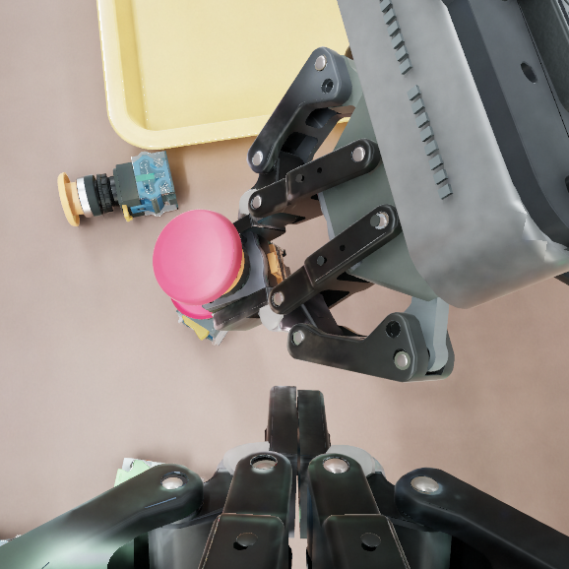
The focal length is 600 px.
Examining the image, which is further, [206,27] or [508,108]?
[206,27]

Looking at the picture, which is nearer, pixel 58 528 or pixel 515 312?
pixel 58 528

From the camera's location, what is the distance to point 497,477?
39.2 cm

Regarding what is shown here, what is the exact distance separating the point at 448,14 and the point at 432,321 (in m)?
0.11

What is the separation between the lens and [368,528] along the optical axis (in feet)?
0.33

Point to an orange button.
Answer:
[97,196]

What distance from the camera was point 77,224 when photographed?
1.388ft

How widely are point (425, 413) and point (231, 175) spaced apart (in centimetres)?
22.3

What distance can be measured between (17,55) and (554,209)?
1.636ft

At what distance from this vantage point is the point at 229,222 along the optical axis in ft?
0.76

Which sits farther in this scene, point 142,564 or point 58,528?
point 142,564

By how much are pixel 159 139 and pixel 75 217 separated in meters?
0.09

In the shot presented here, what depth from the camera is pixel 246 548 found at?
0.10m

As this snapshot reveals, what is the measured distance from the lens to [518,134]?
0.10m

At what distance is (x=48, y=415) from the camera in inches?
15.80

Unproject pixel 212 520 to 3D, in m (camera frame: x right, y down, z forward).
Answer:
(-0.014, 0.047, 0.118)

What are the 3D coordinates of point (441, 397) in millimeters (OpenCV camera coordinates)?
(107, 77, 406)

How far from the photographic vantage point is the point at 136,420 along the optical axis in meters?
0.40
